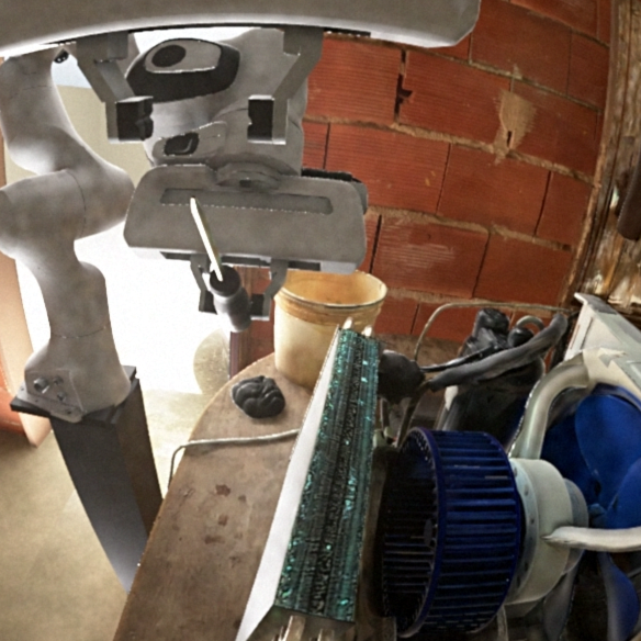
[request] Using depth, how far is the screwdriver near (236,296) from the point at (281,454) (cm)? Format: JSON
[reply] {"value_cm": 39.0}
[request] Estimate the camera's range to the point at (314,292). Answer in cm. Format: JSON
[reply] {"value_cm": 85.2}
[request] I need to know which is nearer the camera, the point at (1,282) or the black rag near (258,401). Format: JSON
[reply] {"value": "black rag near (258,401)"}
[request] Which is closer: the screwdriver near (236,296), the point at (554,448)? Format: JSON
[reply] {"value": "screwdriver near (236,296)"}
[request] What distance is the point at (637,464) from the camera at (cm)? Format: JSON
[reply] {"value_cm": 24.5}
